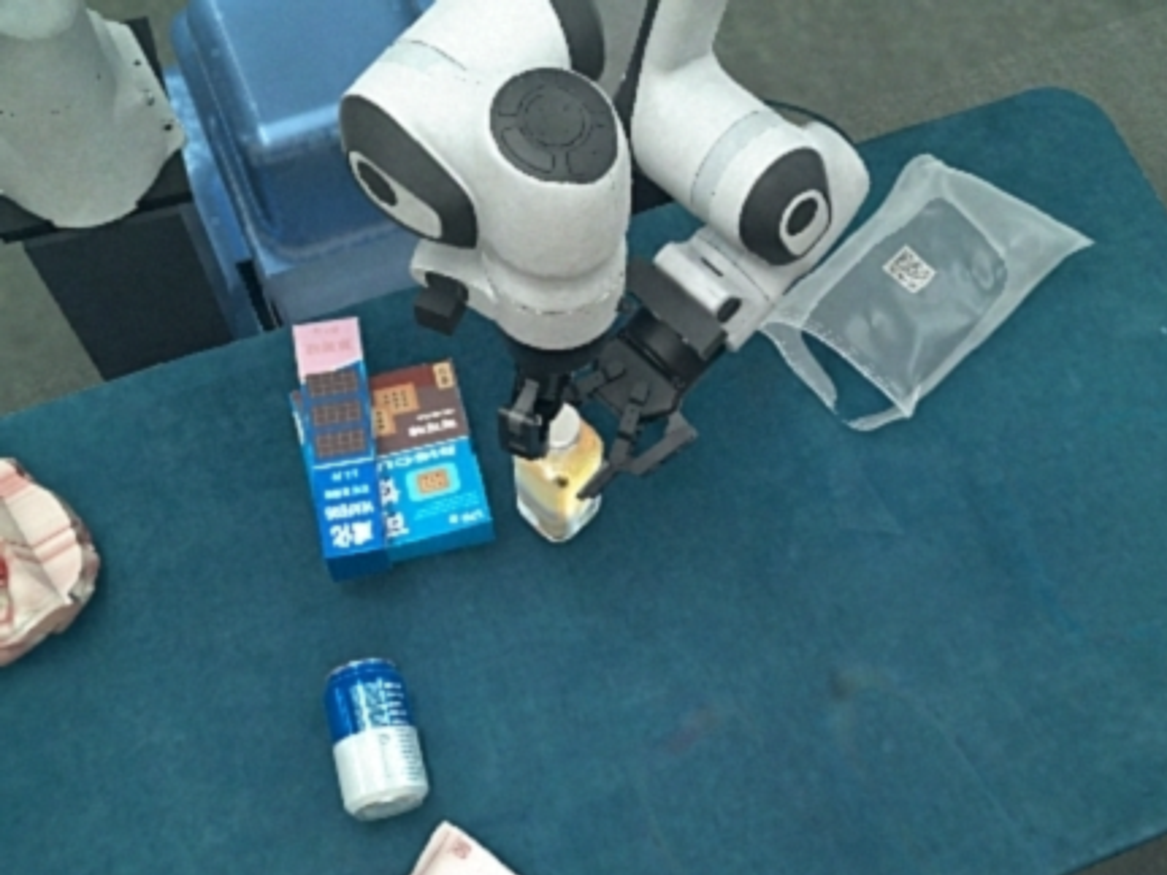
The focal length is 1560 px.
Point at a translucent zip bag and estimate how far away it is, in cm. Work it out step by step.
Location: (927, 274)
Edge pixels: (807, 384), (1009, 195)
Size in the image = √((1009 − 807)² + (384 − 195)²) = 277 px
True size ≈ 24.7 cm
Distance = focal length × true size / size in the image = 1560 × 24.7 / 277 = 139.1 cm
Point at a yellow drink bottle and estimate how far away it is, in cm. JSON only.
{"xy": [553, 491], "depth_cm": 121.2}
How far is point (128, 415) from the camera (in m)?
1.343
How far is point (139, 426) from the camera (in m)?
1.340
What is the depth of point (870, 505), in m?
1.359
